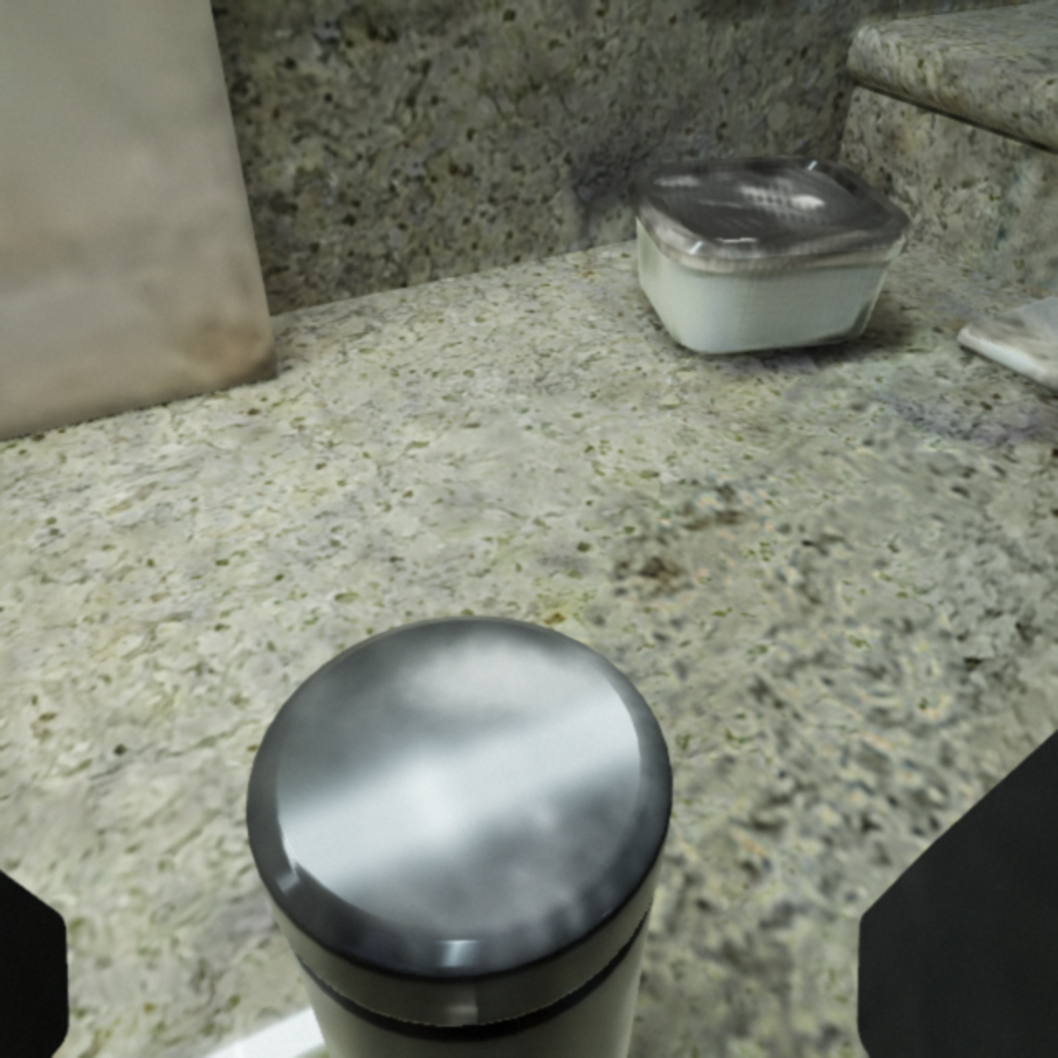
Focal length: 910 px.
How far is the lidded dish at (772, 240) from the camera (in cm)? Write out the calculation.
Actual span ≈ 14.6 cm
Edges: (638, 262), (910, 239)
Span in pixels = √((910 − 638)² + (262 − 239)²) = 273 px
Distance = focal length × actual span ÷ span in pixels = 910 × 14.6 ÷ 273 = 48.7 cm
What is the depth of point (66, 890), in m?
0.26
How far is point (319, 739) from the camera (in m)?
0.14
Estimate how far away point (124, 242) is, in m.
0.42
